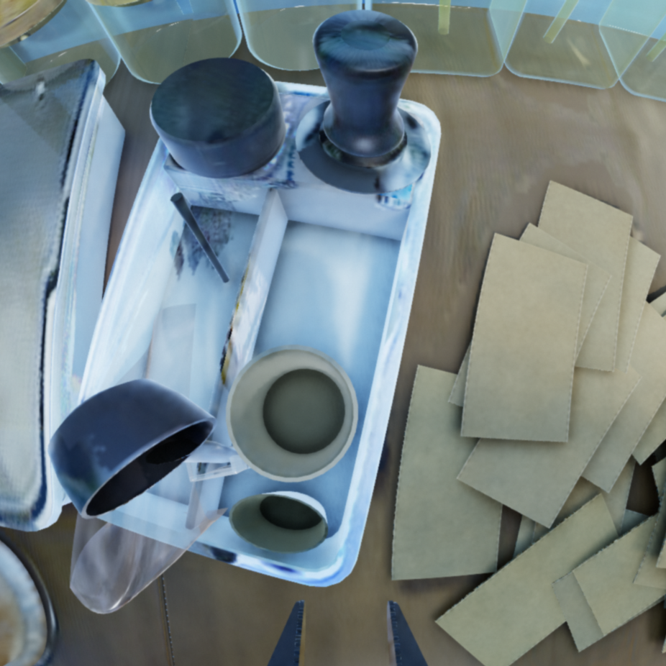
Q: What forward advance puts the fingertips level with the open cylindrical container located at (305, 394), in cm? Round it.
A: 14 cm
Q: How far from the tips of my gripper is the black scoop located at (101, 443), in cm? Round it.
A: 7 cm
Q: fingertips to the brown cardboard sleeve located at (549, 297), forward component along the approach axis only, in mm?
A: 173 mm
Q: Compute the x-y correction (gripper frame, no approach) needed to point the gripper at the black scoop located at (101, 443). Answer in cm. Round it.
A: Left by 6 cm and up by 4 cm
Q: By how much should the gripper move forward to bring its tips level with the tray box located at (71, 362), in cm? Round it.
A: 13 cm
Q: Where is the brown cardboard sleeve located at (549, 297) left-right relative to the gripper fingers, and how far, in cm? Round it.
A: Right by 12 cm
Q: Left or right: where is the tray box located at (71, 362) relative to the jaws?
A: Left
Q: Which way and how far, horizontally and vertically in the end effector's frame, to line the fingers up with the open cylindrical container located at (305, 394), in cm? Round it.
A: Left by 2 cm and down by 2 cm
